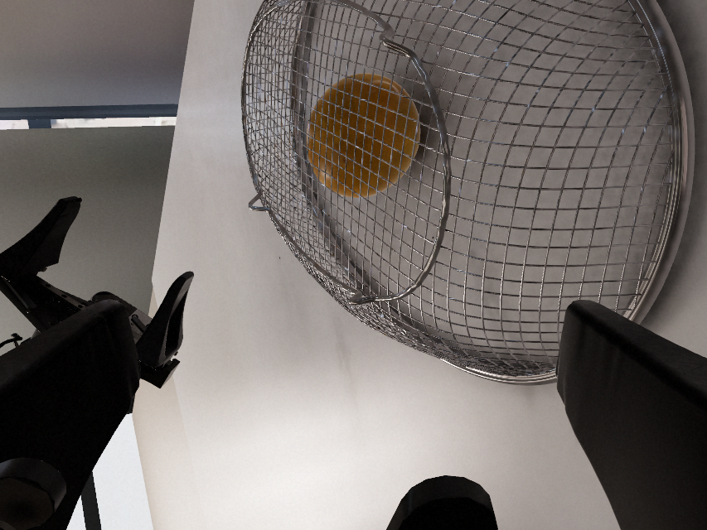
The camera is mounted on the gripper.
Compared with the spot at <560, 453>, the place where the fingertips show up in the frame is higher.
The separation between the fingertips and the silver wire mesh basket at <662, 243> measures 111 mm.
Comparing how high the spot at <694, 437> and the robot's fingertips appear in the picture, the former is lower.
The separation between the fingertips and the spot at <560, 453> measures 151 mm.
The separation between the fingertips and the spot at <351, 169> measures 154 mm.
